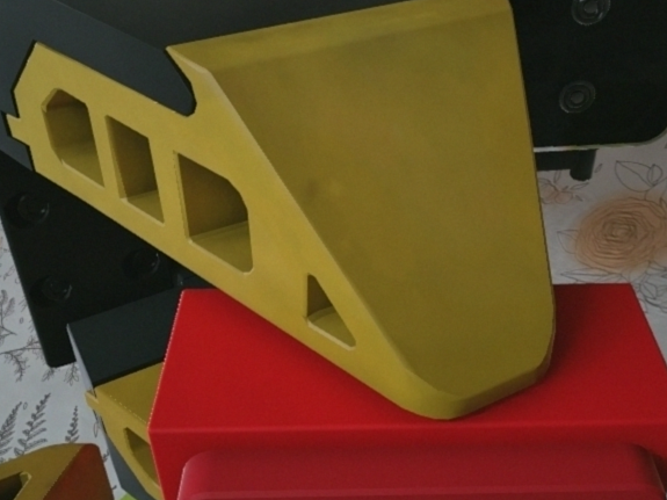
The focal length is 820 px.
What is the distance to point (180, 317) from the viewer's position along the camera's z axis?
0.274 feet

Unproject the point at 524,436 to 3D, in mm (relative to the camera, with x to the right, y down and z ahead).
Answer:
(17, 16, 72)

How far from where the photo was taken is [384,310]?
0.227 feet

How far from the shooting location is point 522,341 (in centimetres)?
7.3

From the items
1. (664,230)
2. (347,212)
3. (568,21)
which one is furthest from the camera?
(664,230)

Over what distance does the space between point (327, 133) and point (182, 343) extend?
2.6cm

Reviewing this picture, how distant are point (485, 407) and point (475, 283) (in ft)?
0.036

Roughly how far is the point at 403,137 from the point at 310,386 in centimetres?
2.4

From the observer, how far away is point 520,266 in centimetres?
7.4

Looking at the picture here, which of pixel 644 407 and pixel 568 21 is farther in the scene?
pixel 568 21

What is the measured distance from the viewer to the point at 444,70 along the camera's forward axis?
0.249 ft

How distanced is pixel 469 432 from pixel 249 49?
3.8 cm

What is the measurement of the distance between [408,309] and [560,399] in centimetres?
1.7

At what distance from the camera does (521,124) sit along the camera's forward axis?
0.253 ft

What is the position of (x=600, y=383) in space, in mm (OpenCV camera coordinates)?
(24, 12, 74)

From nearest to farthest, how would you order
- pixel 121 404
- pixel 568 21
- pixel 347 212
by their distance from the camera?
pixel 347 212 → pixel 121 404 → pixel 568 21

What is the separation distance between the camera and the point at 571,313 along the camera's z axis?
82 mm

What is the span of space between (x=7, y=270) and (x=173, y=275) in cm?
46.7

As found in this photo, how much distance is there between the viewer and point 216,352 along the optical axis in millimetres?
79

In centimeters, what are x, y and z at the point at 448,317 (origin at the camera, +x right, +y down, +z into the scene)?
(1.0, 0.6, 7.1)

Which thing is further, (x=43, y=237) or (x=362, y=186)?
(x=43, y=237)

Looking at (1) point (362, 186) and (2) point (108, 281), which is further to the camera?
(2) point (108, 281)

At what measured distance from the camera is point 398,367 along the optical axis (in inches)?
2.72
